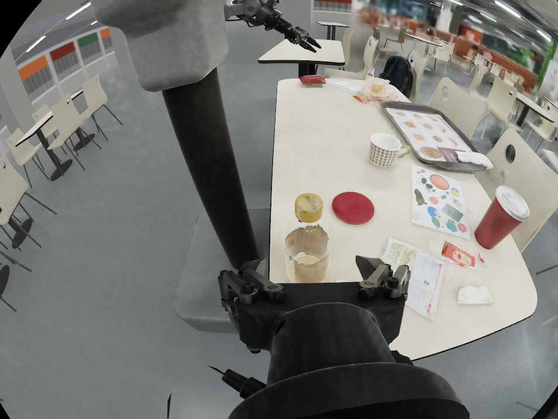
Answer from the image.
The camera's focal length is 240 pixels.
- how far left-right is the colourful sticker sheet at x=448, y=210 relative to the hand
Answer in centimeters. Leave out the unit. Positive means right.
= 33.4
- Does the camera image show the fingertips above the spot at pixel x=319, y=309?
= yes
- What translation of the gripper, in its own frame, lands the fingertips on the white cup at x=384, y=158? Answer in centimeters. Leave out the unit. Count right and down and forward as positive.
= 19.7, -14.5, 32.7
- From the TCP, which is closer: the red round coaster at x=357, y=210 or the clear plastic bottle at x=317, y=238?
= clear plastic bottle
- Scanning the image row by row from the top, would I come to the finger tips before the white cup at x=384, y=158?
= no
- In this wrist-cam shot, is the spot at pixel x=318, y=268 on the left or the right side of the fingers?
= right
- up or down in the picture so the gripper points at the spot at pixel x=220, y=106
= up
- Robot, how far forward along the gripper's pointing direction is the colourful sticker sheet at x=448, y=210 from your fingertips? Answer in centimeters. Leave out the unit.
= 24.3
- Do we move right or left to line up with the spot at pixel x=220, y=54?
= left
